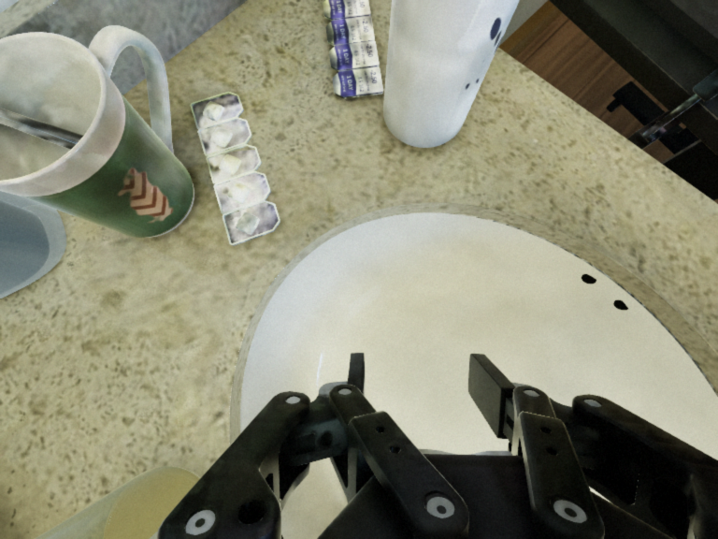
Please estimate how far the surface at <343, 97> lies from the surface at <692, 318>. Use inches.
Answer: about 12.9 inches
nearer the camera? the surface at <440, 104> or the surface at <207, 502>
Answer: the surface at <207, 502>
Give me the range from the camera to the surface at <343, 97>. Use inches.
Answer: about 11.0 inches
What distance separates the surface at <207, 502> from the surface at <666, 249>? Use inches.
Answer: about 13.2 inches
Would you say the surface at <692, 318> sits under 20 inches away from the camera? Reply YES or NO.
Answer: YES
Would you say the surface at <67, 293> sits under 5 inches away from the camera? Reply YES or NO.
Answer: NO
